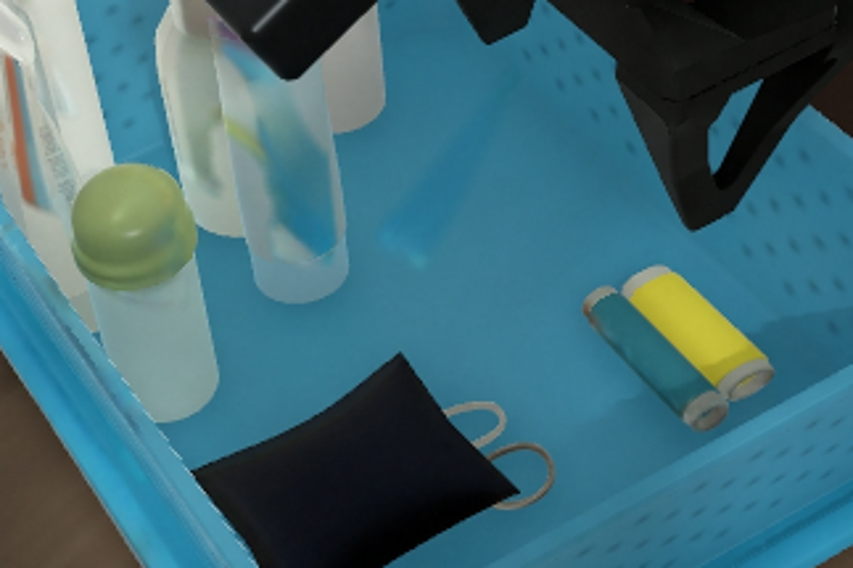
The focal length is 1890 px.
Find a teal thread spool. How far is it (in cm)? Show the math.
Position in the image: (698, 400)
Edge pixels: (589, 294), (719, 425)
Span in pixels = √((719 − 589)² + (425 − 294)²) = 185 px
Actual span ≈ 6.1 cm
Distance = focal length × actual span ÷ span in pixels = 1890 × 6.1 ÷ 185 = 62.3 cm
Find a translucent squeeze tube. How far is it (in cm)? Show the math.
Position in the image: (262, 122)
Edge pixels: (232, 163), (334, 146)
Span in pixels = √((334 − 232)² + (163 − 146)²) = 103 px
Actual span ≈ 3.4 cm
Distance = focal length × actual span ÷ span in pixels = 1890 × 3.4 ÷ 103 = 62.4 cm
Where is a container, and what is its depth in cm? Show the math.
Position in the image: (133, 217)
Edge pixels: (92, 303), (200, 281)
Span in pixels = √((200 − 92)² + (303 − 281)²) = 110 px
Actual span ≈ 3.4 cm
Distance = focal length × actual span ÷ span in pixels = 1890 × 3.4 ÷ 110 = 58.4 cm
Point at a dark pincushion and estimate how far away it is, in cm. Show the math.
Position in the image: (336, 527)
Edge pixels: (248, 546), (451, 424)
Span in pixels = √((451 − 248)² + (546 − 424)²) = 237 px
Actual span ≈ 7.3 cm
Distance = focal length × actual span ÷ span in pixels = 1890 × 7.3 ÷ 237 = 58.2 cm
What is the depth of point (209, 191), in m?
0.662
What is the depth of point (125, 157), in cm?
71.3
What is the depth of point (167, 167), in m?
0.709
